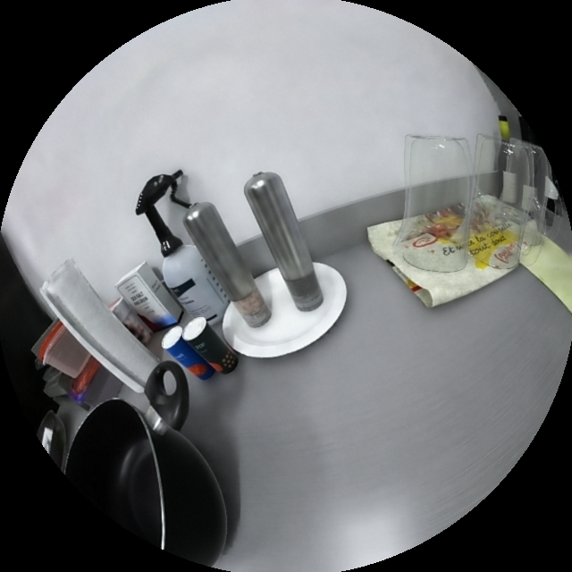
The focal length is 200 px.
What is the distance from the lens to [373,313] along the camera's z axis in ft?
0.89

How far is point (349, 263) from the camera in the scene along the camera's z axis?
1.263ft

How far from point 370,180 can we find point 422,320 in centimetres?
30.3

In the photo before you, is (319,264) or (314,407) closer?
(314,407)

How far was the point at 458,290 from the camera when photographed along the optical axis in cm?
21.1

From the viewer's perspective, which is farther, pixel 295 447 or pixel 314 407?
pixel 314 407

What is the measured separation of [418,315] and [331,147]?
336 millimetres

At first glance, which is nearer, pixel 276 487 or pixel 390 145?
pixel 276 487

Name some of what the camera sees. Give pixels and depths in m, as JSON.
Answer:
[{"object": "patterned towel", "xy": [468, 279], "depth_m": 0.225}, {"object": "white paper towel roll", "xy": [120, 356], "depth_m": 0.260}, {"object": "clear drinking glass", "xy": [509, 250], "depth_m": 0.176}]

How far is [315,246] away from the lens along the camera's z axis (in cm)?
41.8

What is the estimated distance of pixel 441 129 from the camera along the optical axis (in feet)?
0.90

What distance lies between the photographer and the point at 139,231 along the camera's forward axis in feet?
1.20

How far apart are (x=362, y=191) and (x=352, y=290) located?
0.22 meters

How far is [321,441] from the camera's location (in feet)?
0.53

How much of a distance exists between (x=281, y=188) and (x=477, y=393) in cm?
32.5

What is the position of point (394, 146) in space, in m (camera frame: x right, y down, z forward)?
(0.234, -0.302, 0.314)

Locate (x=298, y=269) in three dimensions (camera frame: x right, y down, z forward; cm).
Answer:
(1.6, -2.2, 27.0)

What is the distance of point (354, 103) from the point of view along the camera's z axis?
262mm
